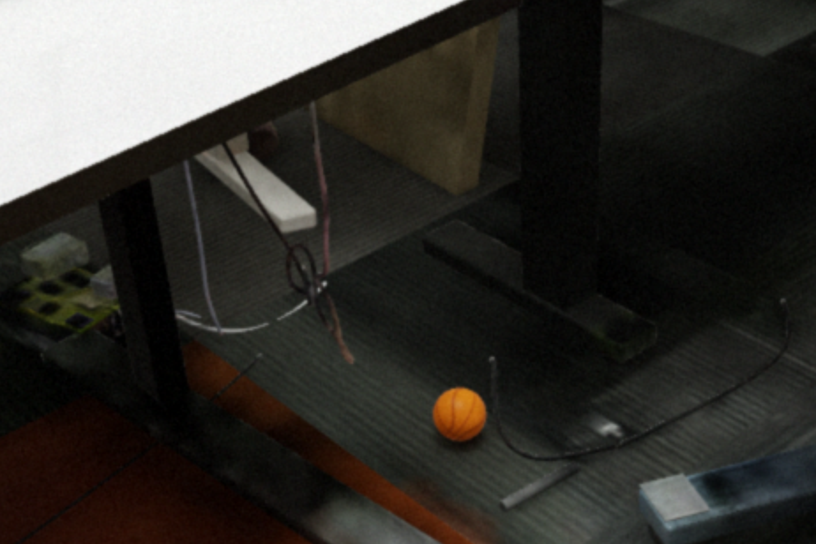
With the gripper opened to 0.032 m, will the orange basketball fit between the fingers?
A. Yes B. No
B
